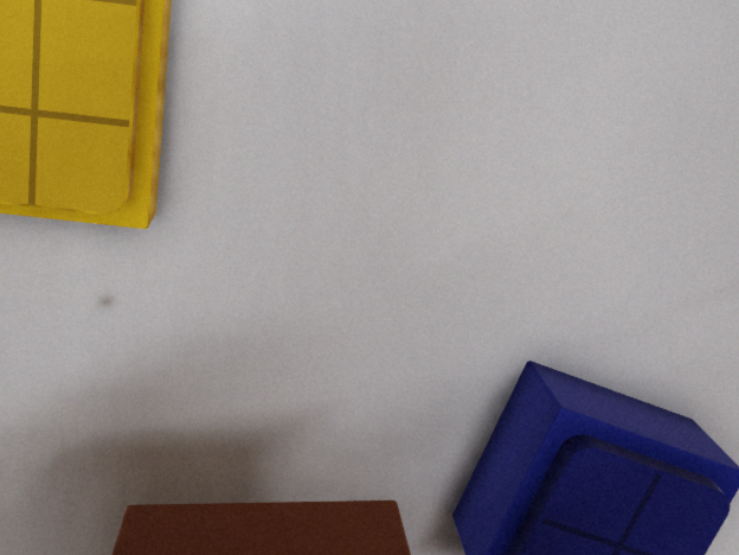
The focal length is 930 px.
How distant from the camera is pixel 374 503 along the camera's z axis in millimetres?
108

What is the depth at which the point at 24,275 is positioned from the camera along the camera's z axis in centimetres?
14.5

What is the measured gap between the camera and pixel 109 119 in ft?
0.412

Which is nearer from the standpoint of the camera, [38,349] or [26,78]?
[26,78]

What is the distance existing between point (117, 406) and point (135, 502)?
0.018 metres

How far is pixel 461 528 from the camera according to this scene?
0.159 metres

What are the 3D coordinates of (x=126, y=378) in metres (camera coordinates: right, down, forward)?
(-0.040, 0.017, 0.152)

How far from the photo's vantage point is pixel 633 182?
150 millimetres

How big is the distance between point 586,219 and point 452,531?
5.9 cm

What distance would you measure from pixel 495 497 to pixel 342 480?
27 mm

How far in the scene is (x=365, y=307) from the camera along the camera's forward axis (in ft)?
0.499

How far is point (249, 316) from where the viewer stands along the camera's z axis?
0.151m

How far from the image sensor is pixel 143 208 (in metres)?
0.134

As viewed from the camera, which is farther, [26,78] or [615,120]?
[615,120]

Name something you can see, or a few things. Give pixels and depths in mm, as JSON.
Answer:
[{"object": "blue square brick", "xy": [590, 510], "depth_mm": 139}]

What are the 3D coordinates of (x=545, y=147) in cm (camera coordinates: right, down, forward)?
(2.7, -2.0, 14.7)

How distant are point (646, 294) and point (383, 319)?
43 mm

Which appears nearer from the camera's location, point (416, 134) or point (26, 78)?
point (26, 78)
